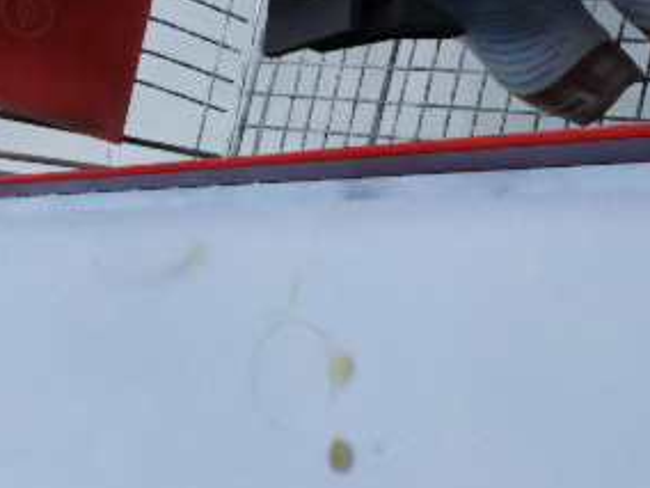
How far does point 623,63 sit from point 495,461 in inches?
14.70

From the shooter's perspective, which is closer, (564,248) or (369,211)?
(564,248)

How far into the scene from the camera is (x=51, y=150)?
1736 mm

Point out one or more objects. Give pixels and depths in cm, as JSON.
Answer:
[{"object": "wire shopping cart", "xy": [19, 12], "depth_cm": 68.5}]

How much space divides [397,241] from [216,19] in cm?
131.3

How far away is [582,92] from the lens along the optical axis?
568 mm

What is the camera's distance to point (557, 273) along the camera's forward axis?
250 millimetres

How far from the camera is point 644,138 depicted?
0.22 metres

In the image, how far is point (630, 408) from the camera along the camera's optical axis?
23.6 centimetres

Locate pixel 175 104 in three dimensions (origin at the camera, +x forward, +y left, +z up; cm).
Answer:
(155.7, 24.7, 23.0)

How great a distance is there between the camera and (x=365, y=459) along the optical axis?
27.7 centimetres

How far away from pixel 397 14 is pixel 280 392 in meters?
0.22

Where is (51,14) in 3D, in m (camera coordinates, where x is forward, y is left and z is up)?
(0.696, 0.205, 0.171)

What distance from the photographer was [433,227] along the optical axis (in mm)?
273

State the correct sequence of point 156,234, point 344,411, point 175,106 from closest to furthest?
point 344,411
point 156,234
point 175,106

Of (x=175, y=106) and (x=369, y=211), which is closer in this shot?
(x=369, y=211)

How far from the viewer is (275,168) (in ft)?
0.96

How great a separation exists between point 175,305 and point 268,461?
65 mm
